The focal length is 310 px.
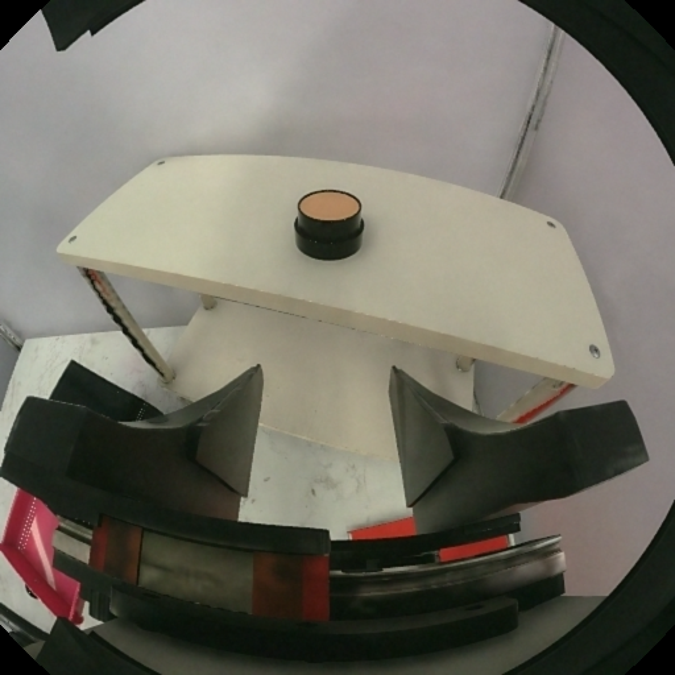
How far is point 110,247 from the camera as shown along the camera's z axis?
0.203 metres

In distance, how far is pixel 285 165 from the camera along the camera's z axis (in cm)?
27.5

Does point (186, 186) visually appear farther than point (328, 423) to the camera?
No

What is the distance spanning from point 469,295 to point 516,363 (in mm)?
51

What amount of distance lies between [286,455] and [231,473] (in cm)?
37.9

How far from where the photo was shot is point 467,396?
0.443m

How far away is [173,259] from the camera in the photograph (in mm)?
191

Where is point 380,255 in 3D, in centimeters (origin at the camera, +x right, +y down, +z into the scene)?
(2.8, -5.4, 19.5)

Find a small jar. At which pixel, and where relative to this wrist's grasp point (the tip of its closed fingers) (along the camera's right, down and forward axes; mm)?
(339, 230), offset (7, -77, 28)

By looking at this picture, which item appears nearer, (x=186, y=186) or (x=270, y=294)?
(x=270, y=294)

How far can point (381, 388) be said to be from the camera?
0.449m

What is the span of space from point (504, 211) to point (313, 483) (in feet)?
1.423

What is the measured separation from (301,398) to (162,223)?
0.991 ft

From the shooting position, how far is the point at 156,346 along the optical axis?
55.3 cm

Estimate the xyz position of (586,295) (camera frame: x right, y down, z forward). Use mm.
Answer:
(200, -33, 187)

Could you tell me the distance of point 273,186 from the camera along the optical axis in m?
0.248

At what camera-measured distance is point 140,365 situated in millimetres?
525
